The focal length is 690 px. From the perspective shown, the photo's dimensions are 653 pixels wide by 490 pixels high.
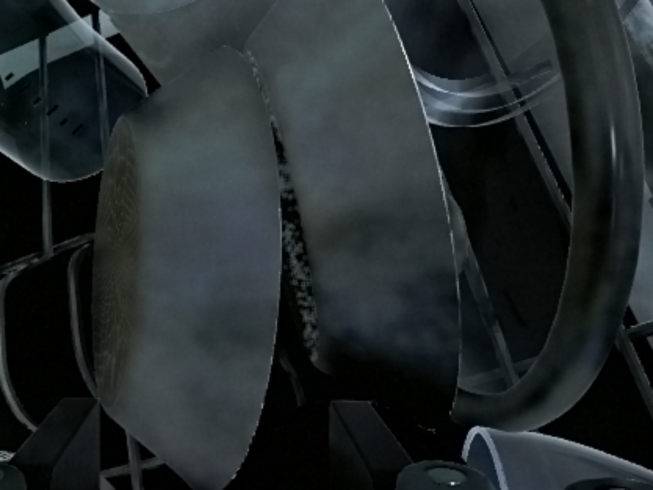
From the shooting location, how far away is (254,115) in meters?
0.162

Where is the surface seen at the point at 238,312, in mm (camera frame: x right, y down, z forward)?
(-20, 15, 152)

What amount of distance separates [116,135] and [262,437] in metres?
0.100

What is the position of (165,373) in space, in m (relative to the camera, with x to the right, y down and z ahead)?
(-0.039, 0.030, 0.161)

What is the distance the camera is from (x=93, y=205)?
0.338m

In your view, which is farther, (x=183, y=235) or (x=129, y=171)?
(x=129, y=171)

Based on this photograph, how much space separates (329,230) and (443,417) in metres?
0.053

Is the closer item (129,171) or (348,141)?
(348,141)

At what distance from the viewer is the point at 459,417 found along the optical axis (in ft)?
0.598

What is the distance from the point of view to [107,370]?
194mm

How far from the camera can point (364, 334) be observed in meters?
0.153

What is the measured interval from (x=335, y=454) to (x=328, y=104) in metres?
0.068

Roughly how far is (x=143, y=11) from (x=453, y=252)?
0.125m

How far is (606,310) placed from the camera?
12.8 cm

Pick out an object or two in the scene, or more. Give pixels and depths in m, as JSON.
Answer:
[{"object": "baby bottle", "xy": [32, 94], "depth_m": 0.222}, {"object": "silver plate", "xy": [188, 223], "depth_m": 0.156}, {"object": "metal dish", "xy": [396, 251], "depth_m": 0.138}]

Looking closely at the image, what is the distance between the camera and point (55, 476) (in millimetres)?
94

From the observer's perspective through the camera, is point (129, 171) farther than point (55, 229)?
No

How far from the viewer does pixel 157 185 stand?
161mm
